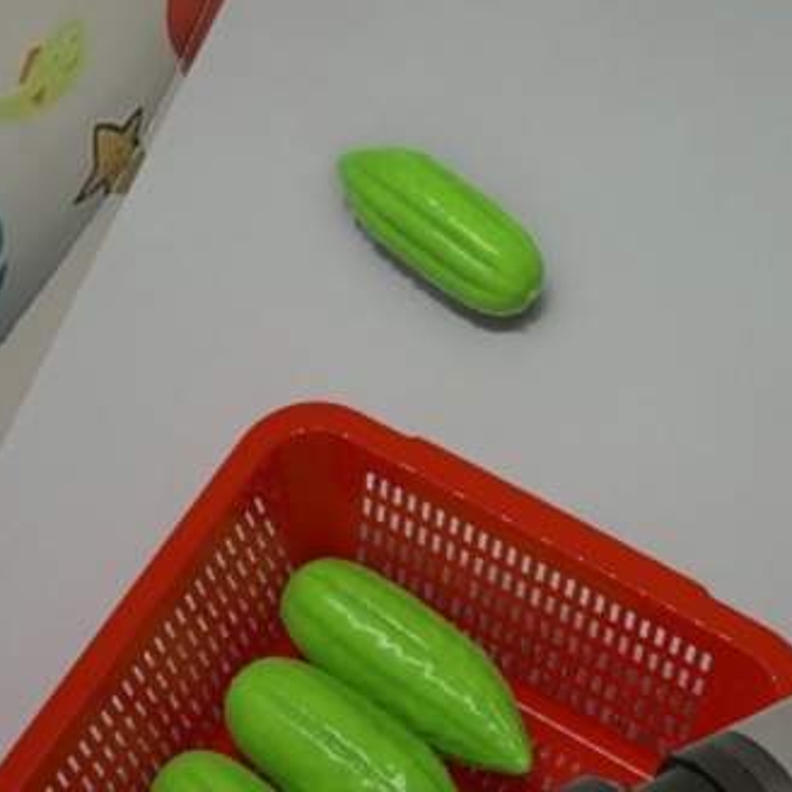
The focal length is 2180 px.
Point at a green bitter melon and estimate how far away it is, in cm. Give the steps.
Pixel: (493, 278)
Opposite edges: (409, 265), (470, 183)
Size in the image = √((470 − 409)² + (265 − 183)²) = 102 px
Real size ≈ 5.0 cm
Distance = focal length × real size / size in the image = 2180 × 5.0 / 102 = 106.9 cm
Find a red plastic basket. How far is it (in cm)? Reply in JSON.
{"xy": [303, 447], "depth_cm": 92.6}
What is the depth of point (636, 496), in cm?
101.7
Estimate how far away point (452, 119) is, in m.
1.15
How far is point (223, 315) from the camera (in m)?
1.08
